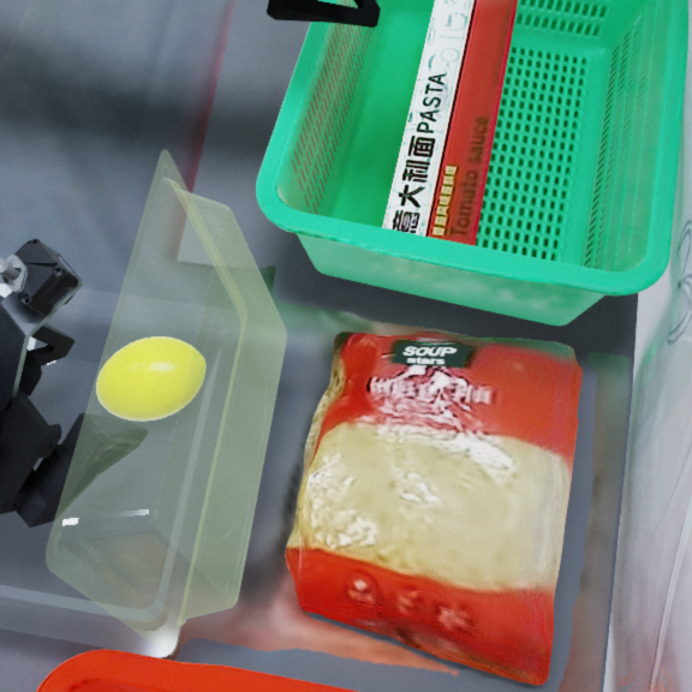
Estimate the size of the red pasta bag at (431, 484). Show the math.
Real size: about 20.7 cm
Edges: (413, 647), (449, 334)
Apparent size = sqrt((449 - 413)^2 + (647 - 334)^2) = 315 px
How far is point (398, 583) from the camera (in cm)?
56.3
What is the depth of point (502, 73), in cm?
70.7
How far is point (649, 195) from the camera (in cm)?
61.1
